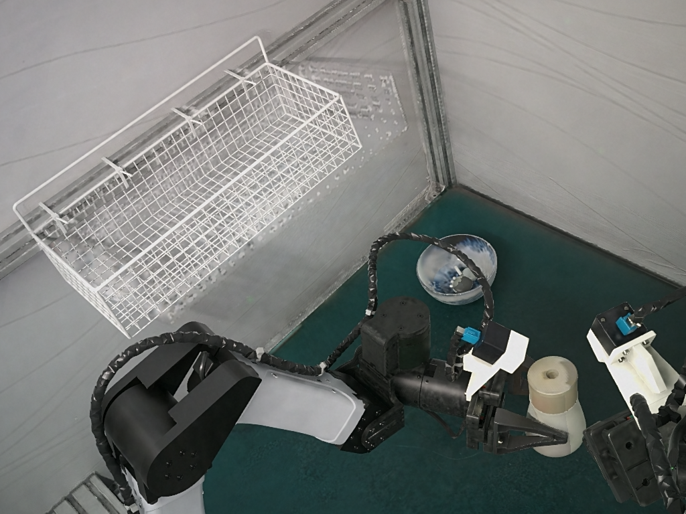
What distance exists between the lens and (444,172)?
1.405m

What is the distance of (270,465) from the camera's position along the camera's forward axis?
1.103m

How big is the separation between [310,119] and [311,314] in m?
0.436

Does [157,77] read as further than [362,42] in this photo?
No

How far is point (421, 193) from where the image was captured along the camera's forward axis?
4.705 ft

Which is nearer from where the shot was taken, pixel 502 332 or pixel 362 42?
pixel 502 332

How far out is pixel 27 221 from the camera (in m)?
0.912

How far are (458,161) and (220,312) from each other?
48.3cm

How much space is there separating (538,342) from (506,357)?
0.352 meters

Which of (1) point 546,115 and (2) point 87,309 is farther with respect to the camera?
(1) point 546,115

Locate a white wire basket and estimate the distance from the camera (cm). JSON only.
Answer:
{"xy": [62, 264], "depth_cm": 87.6}

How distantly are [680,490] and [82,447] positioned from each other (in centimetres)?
84.2

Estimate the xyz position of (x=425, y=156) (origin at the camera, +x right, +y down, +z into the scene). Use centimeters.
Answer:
(13.8, -16.9, 139.7)

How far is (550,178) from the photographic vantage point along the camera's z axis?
4.114 feet

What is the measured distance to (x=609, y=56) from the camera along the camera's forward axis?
1017 mm

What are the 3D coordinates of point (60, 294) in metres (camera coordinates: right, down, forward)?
(-0.337, 0.045, 0.995)

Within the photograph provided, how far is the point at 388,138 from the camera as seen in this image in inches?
51.52

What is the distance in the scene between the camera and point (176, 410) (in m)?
0.678
